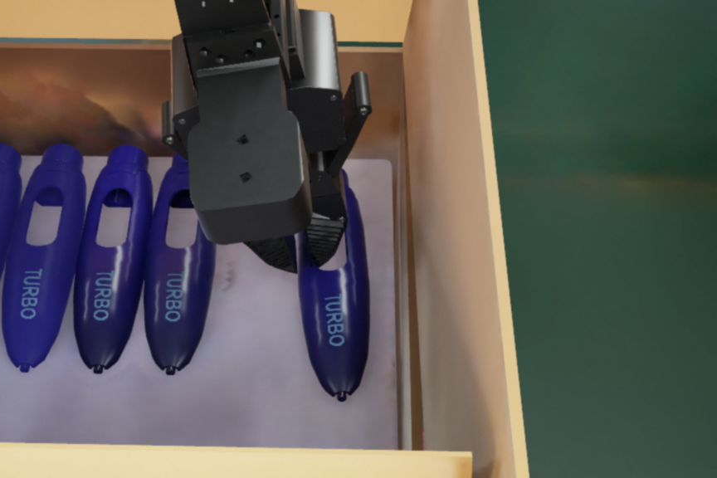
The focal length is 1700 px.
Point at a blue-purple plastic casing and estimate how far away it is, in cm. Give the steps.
Pixel: (330, 292)
Edge pixels: (298, 289), (369, 282)
Span in the image = √((369 − 298)² + (289 − 282)²) = 71 px
Actual span ≈ 3.8 cm
Depth = focal length × actual span ÷ span in the image = 1700 × 3.8 ÷ 71 = 91.0 cm
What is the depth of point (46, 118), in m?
1.02
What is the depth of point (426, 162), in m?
0.81
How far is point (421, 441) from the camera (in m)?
0.75
